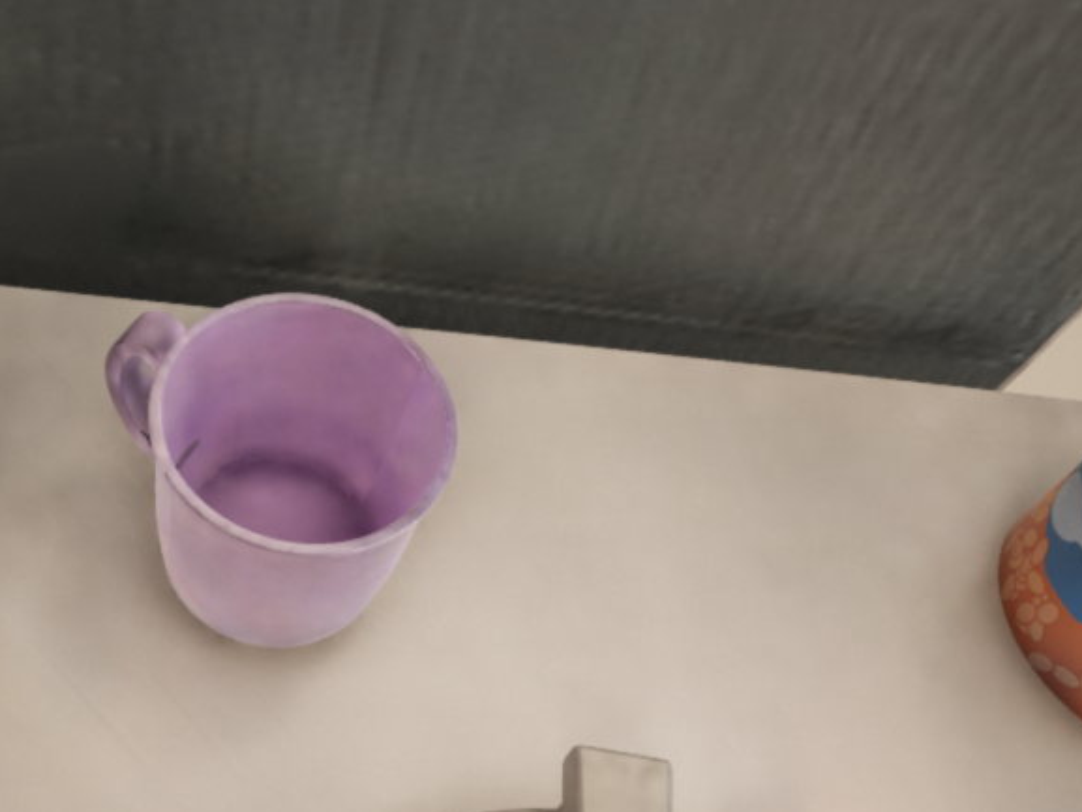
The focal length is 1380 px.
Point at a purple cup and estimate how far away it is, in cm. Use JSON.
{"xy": [255, 462], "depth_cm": 27.4}
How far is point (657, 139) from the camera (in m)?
0.337
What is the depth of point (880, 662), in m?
0.277
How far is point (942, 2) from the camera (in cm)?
30.0
